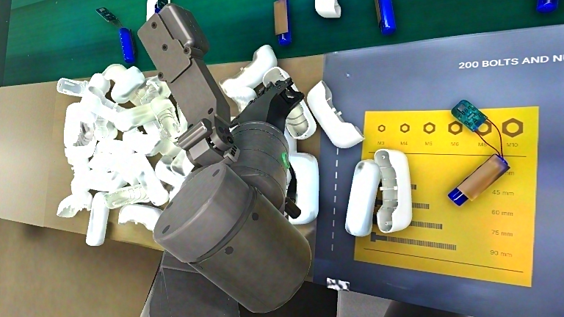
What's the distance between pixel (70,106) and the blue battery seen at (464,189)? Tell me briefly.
68.5 centimeters or so.
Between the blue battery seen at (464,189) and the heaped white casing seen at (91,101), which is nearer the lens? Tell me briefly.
The blue battery is nearer.
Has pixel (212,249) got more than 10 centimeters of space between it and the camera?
yes
